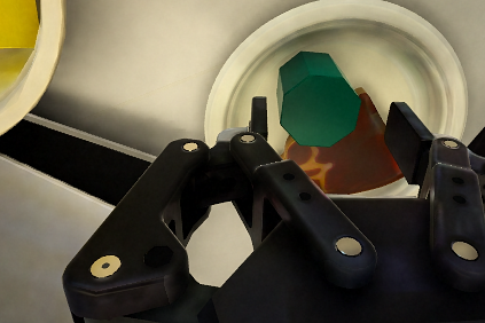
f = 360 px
Question: Left or right: which way must the jaws travel to line up with the surface at x=257, y=91?
Answer: Left

Question: In 3D, how far are the fingertips from the yellow block seen at x=16, y=22? Roughly is fine. Say it as you would aloud.
Answer: Six inches

Question: From the camera, how far is the surface at x=257, y=91? Roughly is fine. Say it as you would aloud.
Answer: Eight inches

